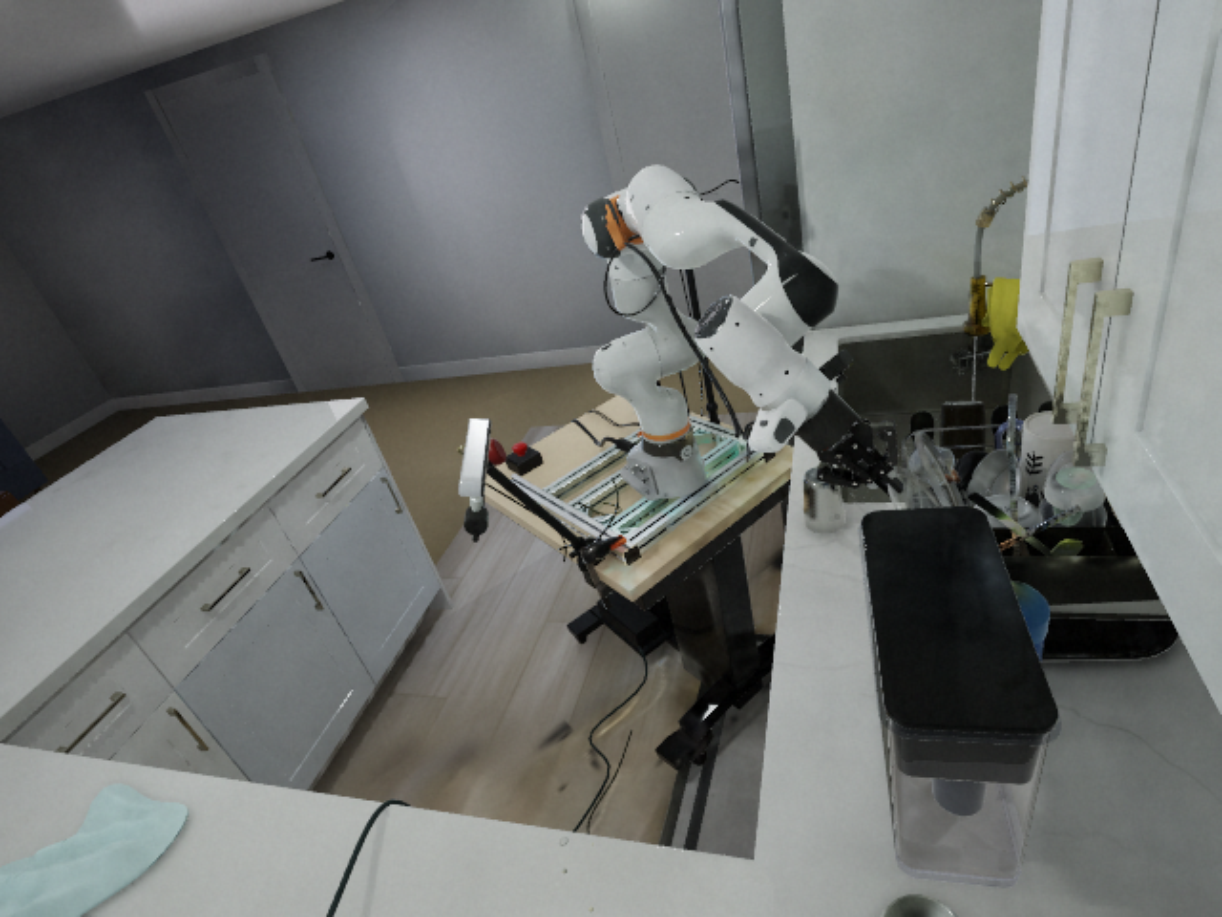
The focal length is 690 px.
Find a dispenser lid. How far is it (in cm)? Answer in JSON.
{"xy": [953, 589], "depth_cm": 65.8}
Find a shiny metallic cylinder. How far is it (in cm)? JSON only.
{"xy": [820, 507], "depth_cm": 113.1}
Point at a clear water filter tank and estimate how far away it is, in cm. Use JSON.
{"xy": [976, 826], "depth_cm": 61.7}
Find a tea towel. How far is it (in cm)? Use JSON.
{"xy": [56, 872], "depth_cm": 87.7}
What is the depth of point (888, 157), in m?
1.580
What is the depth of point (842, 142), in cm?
158.7
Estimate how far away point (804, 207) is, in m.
1.686
